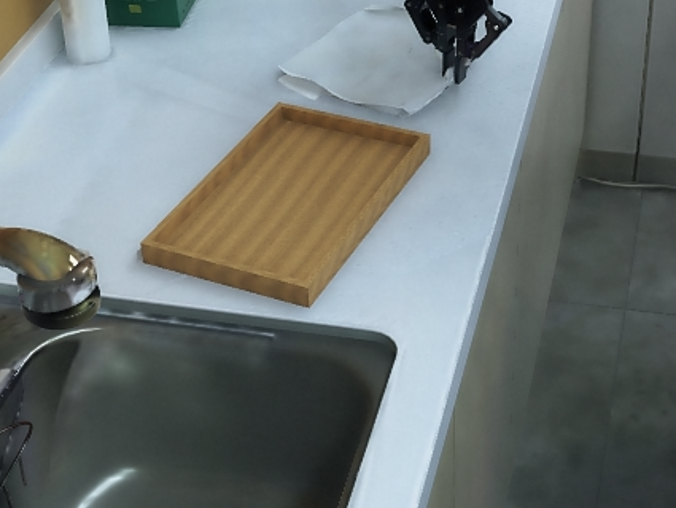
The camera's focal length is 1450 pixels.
Q1. Less than 4 meters between the lens and the white serviette at <384, 78>?
A1. Yes.

Q2. Let me know whether the white paper towel roll at <81, 39> is farther from the camera than 0.9 meters.
A2. Yes.

Q3. What's the depth of the wooden tray wall at <218, 266> in this frame?
A3. Approximately 1.43 meters.

Q4. Depth reading at the spot at <215, 139>?
A4. Approximately 1.66 meters.

Q5. Say which is more distant from the camera: the spot at <637, 279> or the spot at <89, 107>.
A5. The spot at <637, 279>.

Q6. Ranking the spot at <409, 443> and the spot at <470, 392> by distance from the camera, which comes out farther?
A6. The spot at <470, 392>.

Q7. Need to know how much deeper the spot at <632, 381> is than the spot at <42, 18>.
A7. Approximately 0.75 meters.

